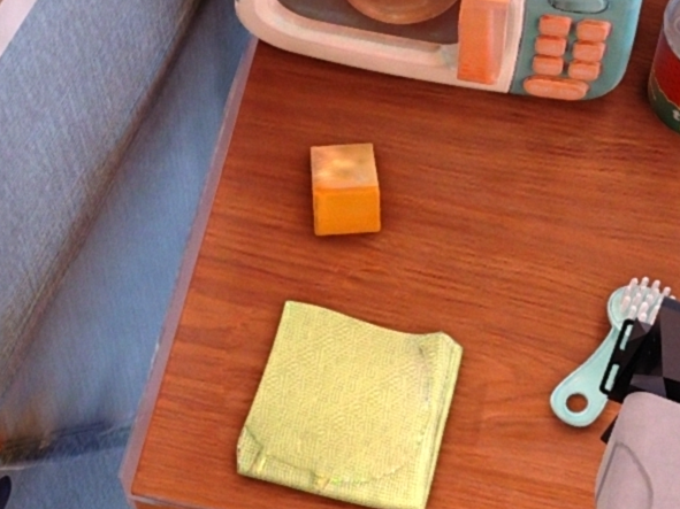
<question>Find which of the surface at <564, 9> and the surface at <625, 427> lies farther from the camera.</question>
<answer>the surface at <564, 9></answer>
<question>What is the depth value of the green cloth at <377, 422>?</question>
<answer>122cm</answer>
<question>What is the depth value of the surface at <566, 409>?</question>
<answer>123cm</answer>
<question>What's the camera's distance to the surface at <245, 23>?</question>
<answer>131cm</answer>
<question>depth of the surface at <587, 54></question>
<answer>125cm</answer>
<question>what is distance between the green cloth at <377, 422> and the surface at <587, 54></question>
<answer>24cm</answer>
